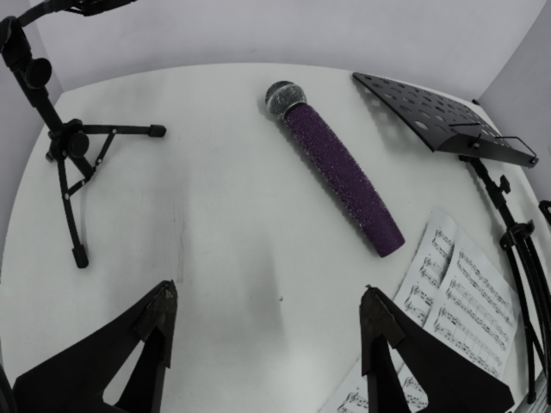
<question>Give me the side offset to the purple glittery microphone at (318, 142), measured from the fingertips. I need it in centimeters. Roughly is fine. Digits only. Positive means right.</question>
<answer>+5</answer>
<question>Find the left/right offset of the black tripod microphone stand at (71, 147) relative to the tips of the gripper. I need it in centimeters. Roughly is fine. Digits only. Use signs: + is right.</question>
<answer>-17</answer>
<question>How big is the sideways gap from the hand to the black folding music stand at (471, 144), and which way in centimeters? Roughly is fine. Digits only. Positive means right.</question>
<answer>+24</answer>
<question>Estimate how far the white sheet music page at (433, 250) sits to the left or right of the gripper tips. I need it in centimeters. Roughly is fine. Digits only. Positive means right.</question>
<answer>+19</answer>
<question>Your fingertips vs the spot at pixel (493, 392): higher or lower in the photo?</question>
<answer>higher</answer>
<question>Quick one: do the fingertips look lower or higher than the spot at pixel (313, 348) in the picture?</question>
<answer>higher</answer>
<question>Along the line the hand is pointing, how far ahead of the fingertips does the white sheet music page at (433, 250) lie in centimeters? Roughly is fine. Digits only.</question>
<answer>11</answer>
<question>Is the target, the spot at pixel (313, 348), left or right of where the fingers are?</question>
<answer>right</answer>
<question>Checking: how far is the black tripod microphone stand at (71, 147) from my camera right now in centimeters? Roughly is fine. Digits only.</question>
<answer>14</answer>
